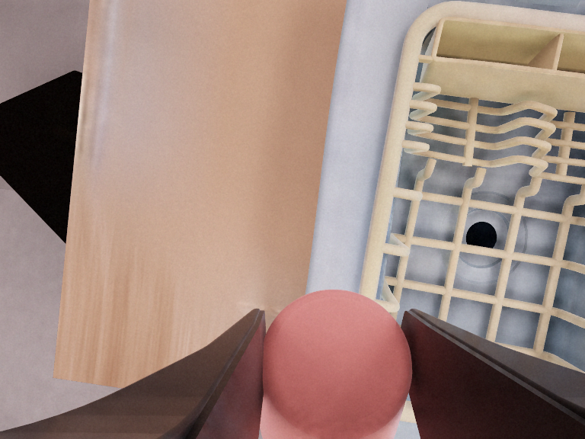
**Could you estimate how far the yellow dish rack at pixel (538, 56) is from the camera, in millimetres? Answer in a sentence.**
From the viewpoint of this photo, the yellow dish rack at pixel (538, 56) is 223mm away.

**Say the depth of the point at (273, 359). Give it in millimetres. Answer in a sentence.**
The estimated depth of the point at (273, 359) from the camera is 106mm.

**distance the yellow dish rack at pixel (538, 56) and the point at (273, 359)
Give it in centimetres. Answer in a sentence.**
The distance of the yellow dish rack at pixel (538, 56) from the point at (273, 359) is about 20cm.

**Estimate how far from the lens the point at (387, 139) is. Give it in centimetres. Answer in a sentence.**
Measured from the camera, the point at (387, 139) is 21cm away.

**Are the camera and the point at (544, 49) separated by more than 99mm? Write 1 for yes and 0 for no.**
1

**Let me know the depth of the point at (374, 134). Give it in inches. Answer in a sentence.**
Measured from the camera, the point at (374, 134) is 9in away.

